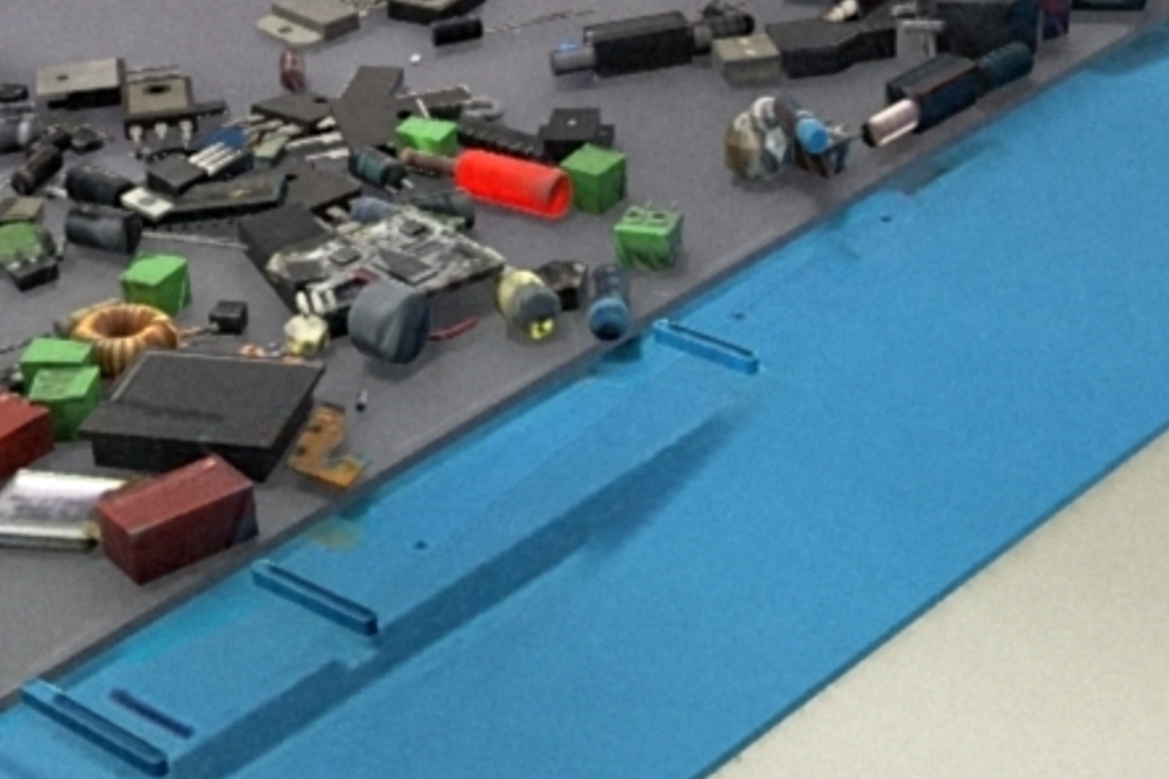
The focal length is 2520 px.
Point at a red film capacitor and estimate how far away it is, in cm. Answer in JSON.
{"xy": [157, 534], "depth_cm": 40.2}
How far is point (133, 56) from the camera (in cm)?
58.8
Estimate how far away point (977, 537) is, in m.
0.406
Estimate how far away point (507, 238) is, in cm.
49.8
